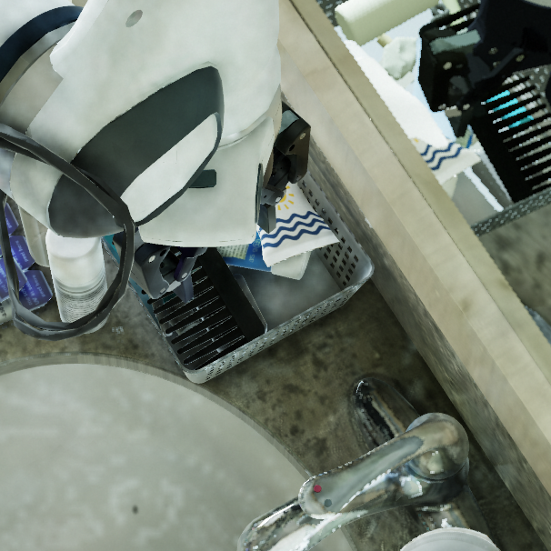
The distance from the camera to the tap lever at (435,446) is 100.3 cm.
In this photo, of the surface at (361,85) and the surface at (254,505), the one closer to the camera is the surface at (361,85).
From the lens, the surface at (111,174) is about 77.2 cm away.
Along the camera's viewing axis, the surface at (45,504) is 120.8 cm out.
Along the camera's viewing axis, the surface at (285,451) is 111.2 cm out.
